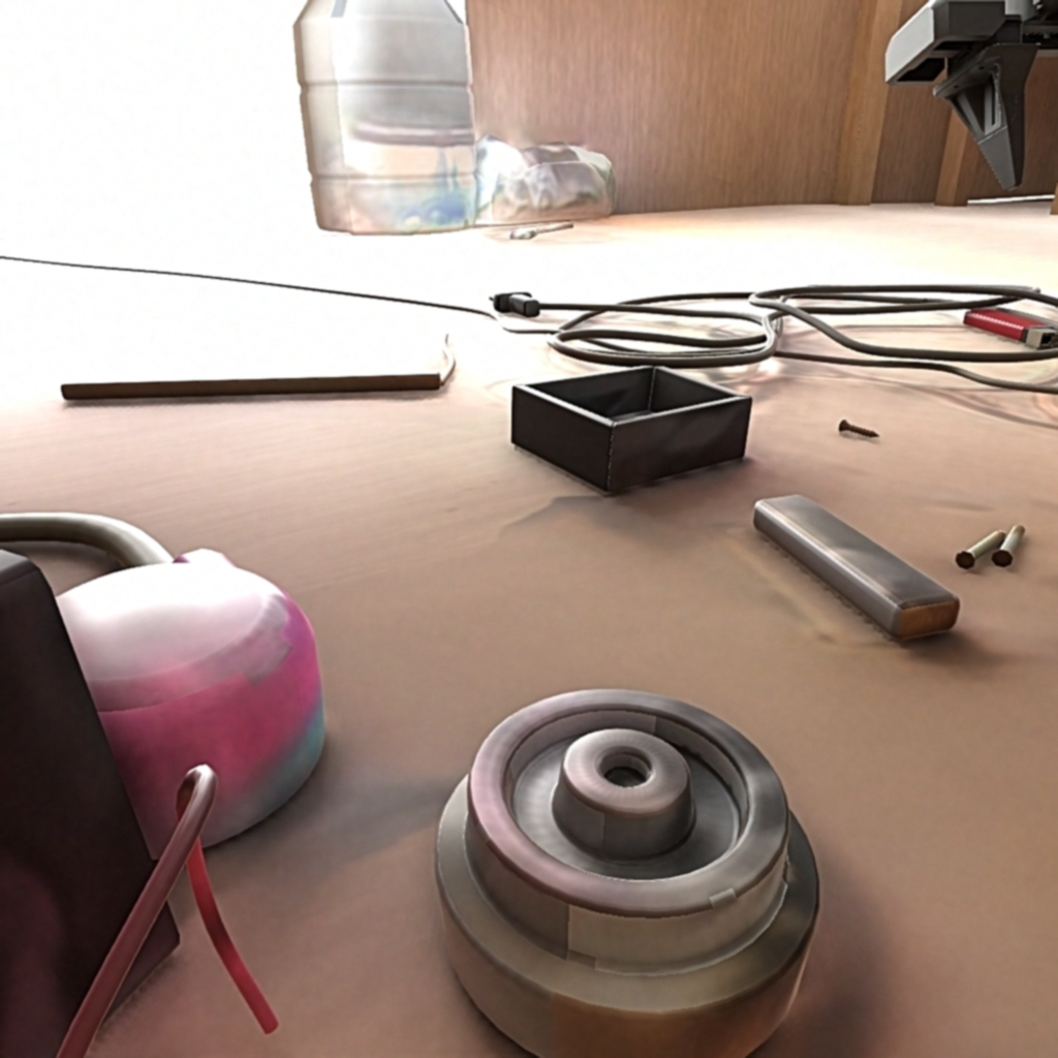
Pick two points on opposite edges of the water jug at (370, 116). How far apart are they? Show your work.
Real size ~ 24.5 cm
Edges: (301, 121), (473, 111)
Size in the image = sqrt((473 - 301)**2 + (121 - 111)**2) = 172 px
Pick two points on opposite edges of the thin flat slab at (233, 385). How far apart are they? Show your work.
Real size ~ 20.9 cm
Edges: (61, 390), (441, 380)
Size in the image = sqrt((441 - 61)**2 + (390 - 380)**2) = 380 px
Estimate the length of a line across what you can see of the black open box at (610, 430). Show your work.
Real size ~ 10.3 cm
Edges: (514, 444), (750, 410)
Size in the image = sqrt((750 - 514)**2 + (444 - 410)**2) = 238 px
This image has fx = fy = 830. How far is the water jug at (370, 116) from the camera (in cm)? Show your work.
Distance = focal length * real size / size in the image = 830 * 24.5 / 172 = 118.2 cm
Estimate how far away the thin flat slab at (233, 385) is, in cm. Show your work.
Distance = focal length * real size / size in the image = 830 * 20.9 / 380 = 45.6 cm
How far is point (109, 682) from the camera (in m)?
0.150
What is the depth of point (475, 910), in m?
0.126
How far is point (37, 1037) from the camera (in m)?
0.115
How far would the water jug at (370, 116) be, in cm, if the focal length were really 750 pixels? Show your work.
Distance = focal length * real size / size in the image = 750 * 24.5 / 172 = 106.8 cm
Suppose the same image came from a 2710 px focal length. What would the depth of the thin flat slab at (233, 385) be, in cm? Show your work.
Distance = focal length * real size / size in the image = 2710 * 20.9 / 380 = 149.0 cm
